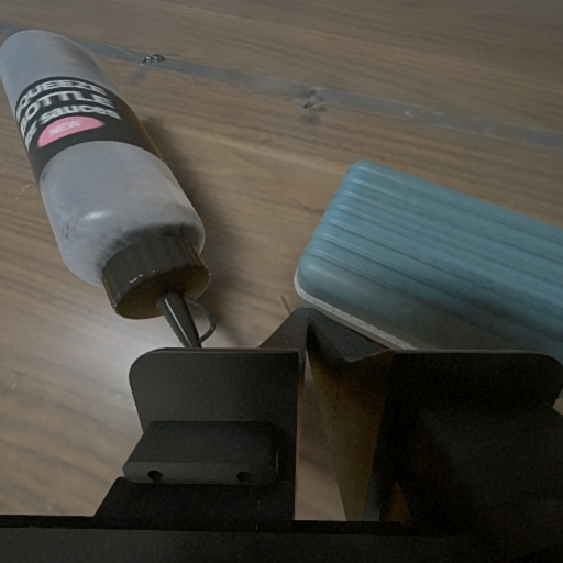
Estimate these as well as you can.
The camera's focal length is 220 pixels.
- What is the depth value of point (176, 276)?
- 9.4 centimeters
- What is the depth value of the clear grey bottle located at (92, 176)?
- 8.9 centimeters
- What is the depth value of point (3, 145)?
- 18.3 centimeters
